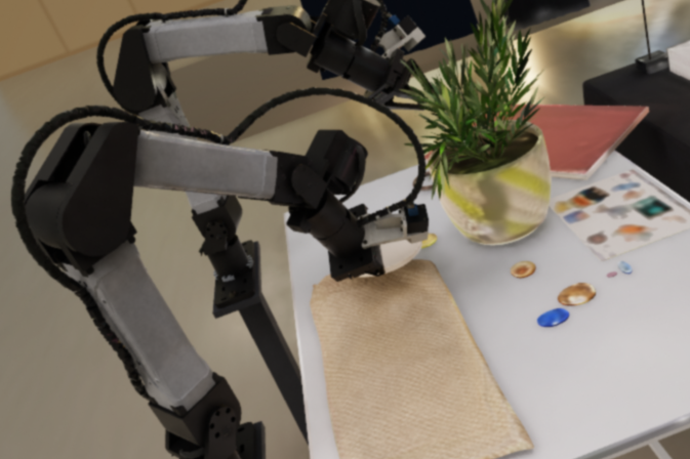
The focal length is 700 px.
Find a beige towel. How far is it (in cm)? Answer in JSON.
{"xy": [446, 407], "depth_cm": 81.9}
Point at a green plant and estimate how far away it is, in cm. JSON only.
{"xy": [497, 196], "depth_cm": 101.2}
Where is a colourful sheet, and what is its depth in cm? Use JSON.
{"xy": [620, 224], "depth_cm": 104.0}
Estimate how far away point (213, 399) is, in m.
0.748
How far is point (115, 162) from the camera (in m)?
0.628
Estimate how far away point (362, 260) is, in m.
0.922
